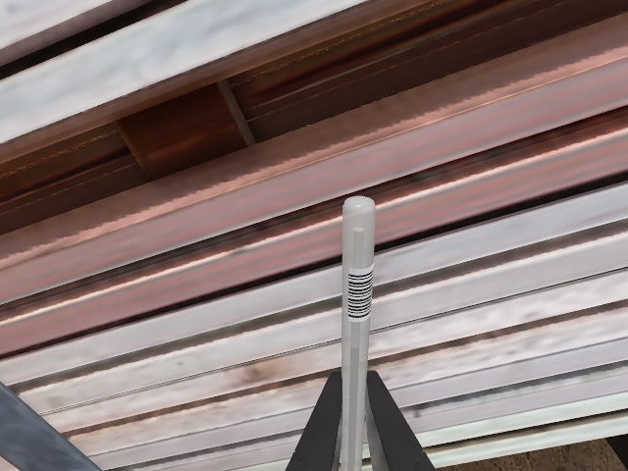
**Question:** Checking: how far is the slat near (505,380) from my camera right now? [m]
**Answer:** I'd estimate 0.149 m.

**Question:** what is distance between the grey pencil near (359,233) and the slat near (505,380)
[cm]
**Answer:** Roughly 11.9 cm in a straight line.

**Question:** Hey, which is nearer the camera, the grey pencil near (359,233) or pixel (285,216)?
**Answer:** The grey pencil near (359,233) is the nearer one.

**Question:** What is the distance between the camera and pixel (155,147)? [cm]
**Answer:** It's 20.2 cm away.

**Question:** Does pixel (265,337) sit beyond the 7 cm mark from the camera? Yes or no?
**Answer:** Yes.

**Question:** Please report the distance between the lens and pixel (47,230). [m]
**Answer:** Approximately 0.183 m.

